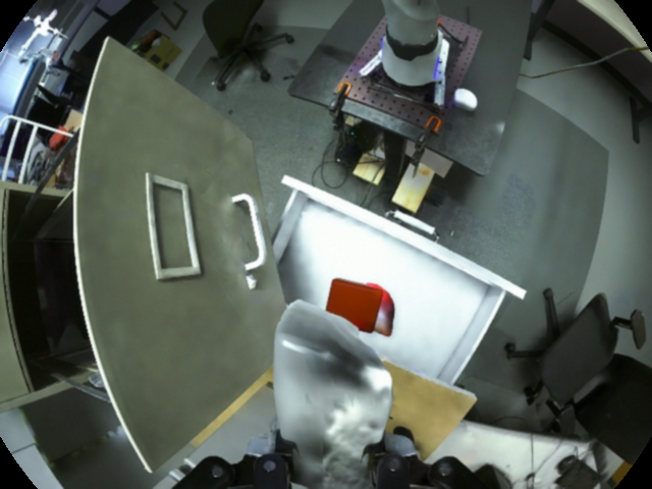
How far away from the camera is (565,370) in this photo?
2.309 ft

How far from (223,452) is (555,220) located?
70.39 inches

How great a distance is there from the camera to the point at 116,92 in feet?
0.460

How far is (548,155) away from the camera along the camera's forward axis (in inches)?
44.19

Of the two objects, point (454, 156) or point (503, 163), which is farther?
point (503, 163)

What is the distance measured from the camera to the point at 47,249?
1.379 feet

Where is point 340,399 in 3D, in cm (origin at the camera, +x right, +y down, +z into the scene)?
(0.5, 5.5, 8.2)

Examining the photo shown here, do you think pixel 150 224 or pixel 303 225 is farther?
pixel 303 225

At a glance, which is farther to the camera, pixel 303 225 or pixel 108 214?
pixel 303 225

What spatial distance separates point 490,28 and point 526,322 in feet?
4.798

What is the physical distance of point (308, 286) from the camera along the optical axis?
0.667 metres

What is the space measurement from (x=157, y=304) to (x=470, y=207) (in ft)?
4.715

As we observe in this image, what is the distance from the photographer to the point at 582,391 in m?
0.640

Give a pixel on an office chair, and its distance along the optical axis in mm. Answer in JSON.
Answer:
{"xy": [585, 386], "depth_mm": 650}

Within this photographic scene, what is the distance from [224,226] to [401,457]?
274 millimetres

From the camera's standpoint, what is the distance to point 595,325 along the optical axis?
26.52 inches

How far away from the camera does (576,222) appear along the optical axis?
3.531ft

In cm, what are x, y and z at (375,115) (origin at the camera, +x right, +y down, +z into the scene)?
(12.8, -33.3, 61.0)
